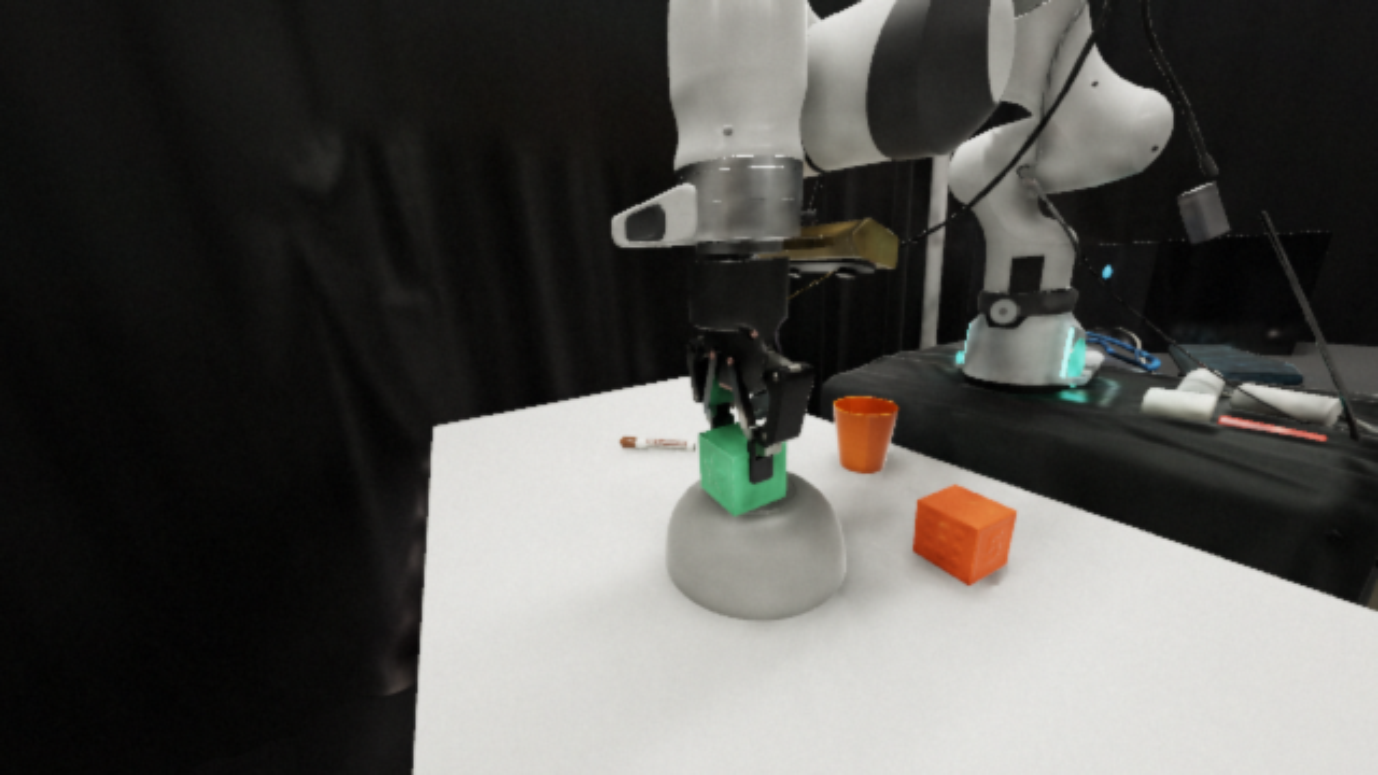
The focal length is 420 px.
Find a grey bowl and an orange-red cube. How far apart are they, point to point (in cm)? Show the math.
Grey bowl: at (797, 565), depth ≈ 32.8 cm
Orange-red cube: at (944, 530), depth ≈ 36.1 cm
Offset in the image plane ≈ 13.6 cm
Depth offset = 36.1 - 32.8 = 3.3 cm
Total distance = √(offset in the image plane² + depth offset²) = √(13.6² + 3.3²) = 14.0 cm
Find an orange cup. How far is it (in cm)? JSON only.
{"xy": [868, 442], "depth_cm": 52.4}
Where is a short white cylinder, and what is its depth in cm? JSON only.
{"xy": [1183, 405], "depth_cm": 49.9}
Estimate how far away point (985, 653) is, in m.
0.292
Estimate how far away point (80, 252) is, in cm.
69.7
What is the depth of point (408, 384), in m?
0.965
